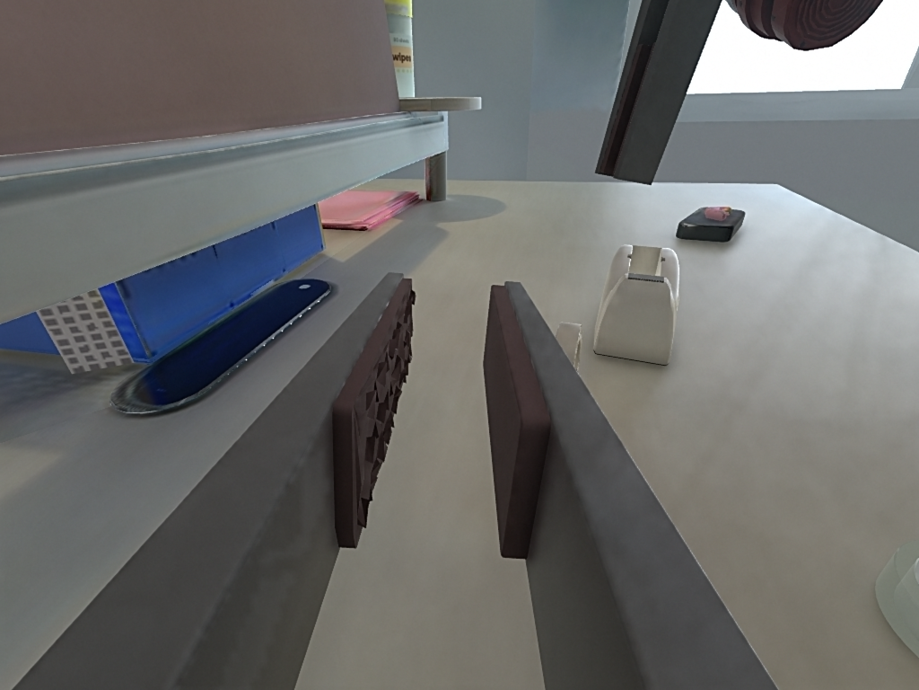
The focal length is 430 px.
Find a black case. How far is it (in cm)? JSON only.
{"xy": [701, 231], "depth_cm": 50.7}
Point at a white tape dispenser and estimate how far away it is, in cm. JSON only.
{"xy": [636, 269], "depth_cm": 35.6}
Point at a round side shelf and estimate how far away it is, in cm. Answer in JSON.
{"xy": [410, 102], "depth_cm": 55.3}
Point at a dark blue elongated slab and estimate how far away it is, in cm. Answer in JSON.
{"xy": [239, 331], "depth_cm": 33.2}
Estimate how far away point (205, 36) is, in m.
0.262
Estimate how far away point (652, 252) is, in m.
0.345
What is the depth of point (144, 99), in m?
0.229
